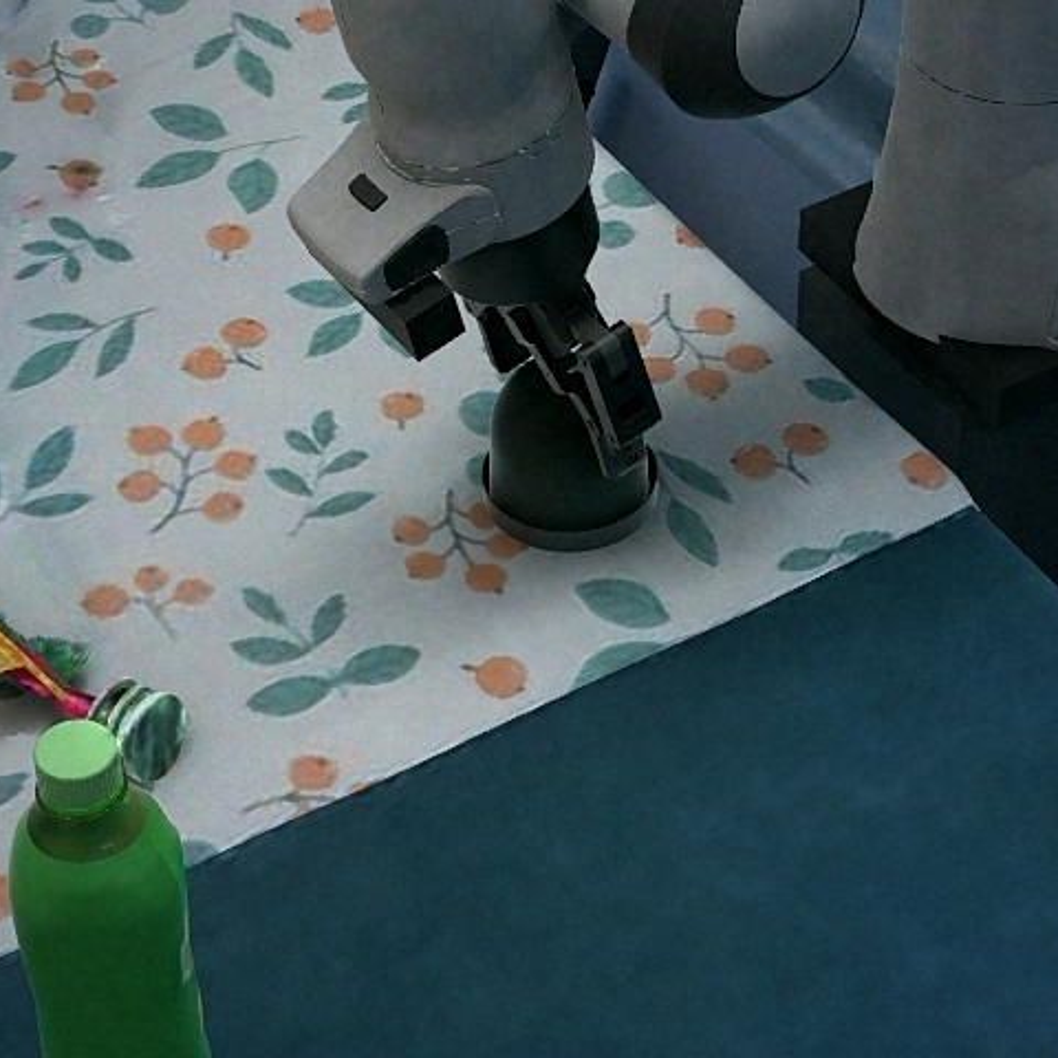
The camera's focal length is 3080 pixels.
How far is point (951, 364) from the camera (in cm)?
153.7
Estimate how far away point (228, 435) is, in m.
1.517
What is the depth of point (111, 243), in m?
1.624
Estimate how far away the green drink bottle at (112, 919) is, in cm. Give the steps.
True size ≈ 6.1 cm
Edge pixels: (15, 933), (187, 909)
Size in the image = √((187 − 15)² + (933 − 909)²) = 174 px
Distance from the camera = focal length × true size / size in the image = 3080 × 6.1 / 174 = 108.0 cm
